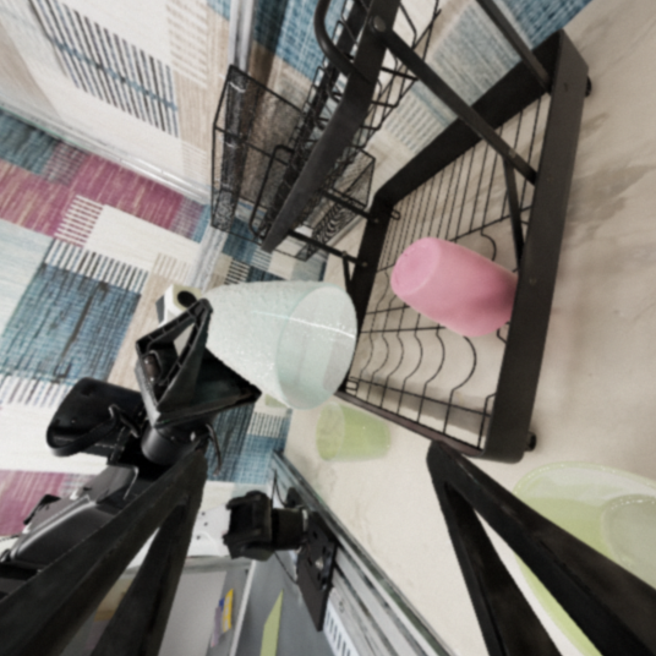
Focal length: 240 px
<question>What is the depth value of the black wire tiered shelf near x=231, y=214? Answer in centimeters.</question>
<answer>59.1 centimeters</answer>
<question>how far is it the spot at pixel x=424, y=244 to the opaque pink cup near x=468, y=307
Answer in centimeters.</question>
<answer>7.1 centimeters</answer>
<question>How far is the black dish rack near x=504, y=443 away from the green clear cup near x=334, y=435? Answer in centimeters.</question>
<answer>24.3 centimeters</answer>
<question>Quick one: the black dish rack near x=504, y=443 nearer the lens than the green clear cup near x=334, y=435? Yes or no?</question>
<answer>yes</answer>
<question>Which of the spot at pixel x=294, y=437 and the translucent pale teal cup near x=291, y=365 is the camera farther from?</question>
<answer>the spot at pixel x=294, y=437</answer>
<question>What's the z-distance of the opaque pink cup near x=468, y=307 from the camera? Answer in centimeters.</question>
<answer>22.7 centimeters</answer>
<question>does the spot at pixel x=602, y=127 sit closer to the lens than the spot at pixel x=654, y=262 does
Yes or no?</question>
<answer>no</answer>
